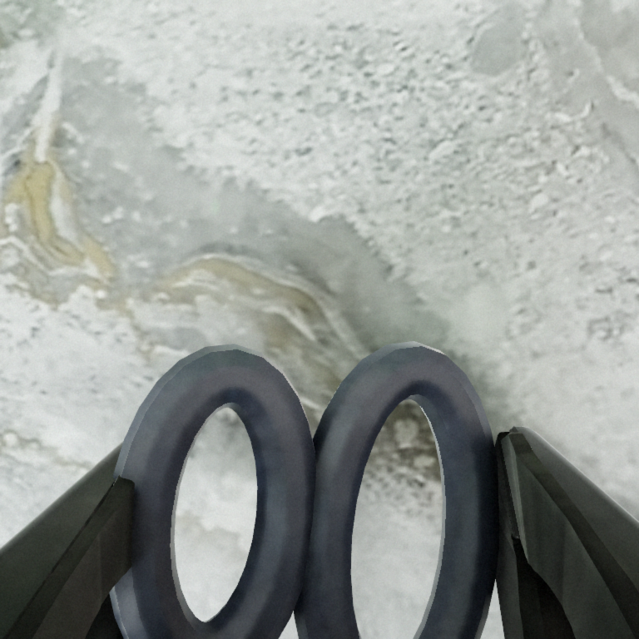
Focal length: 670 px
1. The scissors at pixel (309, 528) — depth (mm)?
About 83 mm.
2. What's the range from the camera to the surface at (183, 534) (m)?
About 0.138 m.
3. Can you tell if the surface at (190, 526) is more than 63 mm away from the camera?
Yes.
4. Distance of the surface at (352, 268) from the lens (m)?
About 0.137 m.
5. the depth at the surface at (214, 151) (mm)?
About 137 mm.
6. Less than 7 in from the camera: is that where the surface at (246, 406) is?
Yes.
